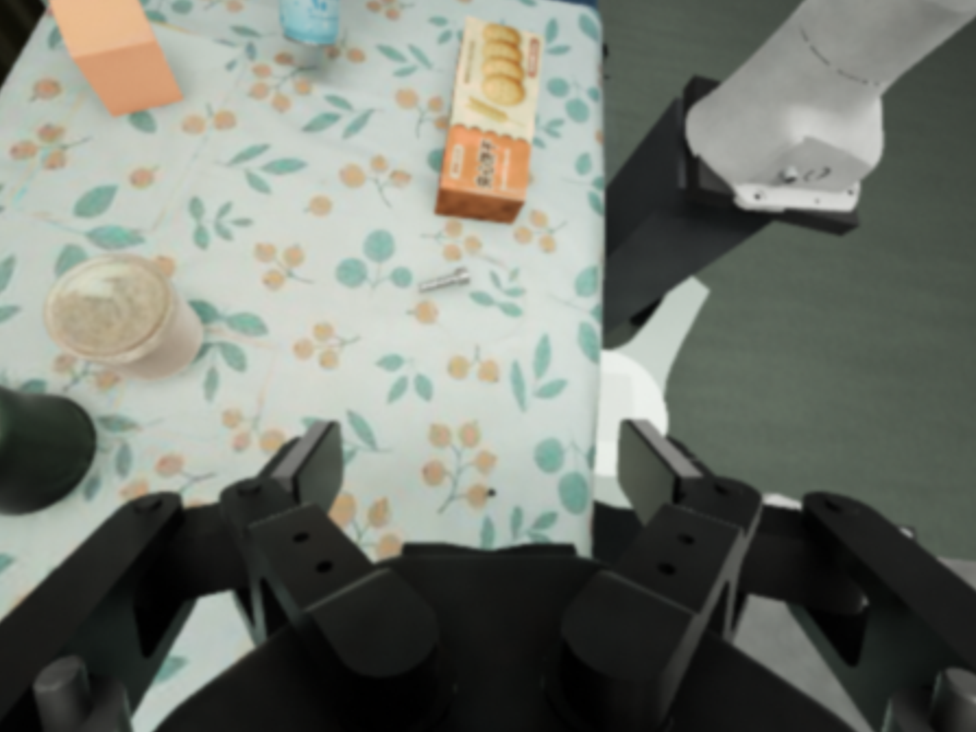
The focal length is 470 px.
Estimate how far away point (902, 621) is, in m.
0.068
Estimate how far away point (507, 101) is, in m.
0.486
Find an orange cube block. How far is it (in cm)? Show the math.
Pixel: (118, 71)
Edge pixels: (78, 65), (152, 32)
Size in the image = √((152 − 78)² + (65 − 32)²) = 81 px
Actual size ≈ 6.7 cm
Distance = focal length × actual size / size in the image = 470 × 6.7 / 81 = 38.9 cm
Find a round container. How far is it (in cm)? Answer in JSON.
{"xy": [184, 348], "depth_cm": 37.3}
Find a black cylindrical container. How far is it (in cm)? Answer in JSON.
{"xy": [29, 462], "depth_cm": 30.3}
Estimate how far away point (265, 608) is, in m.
0.080
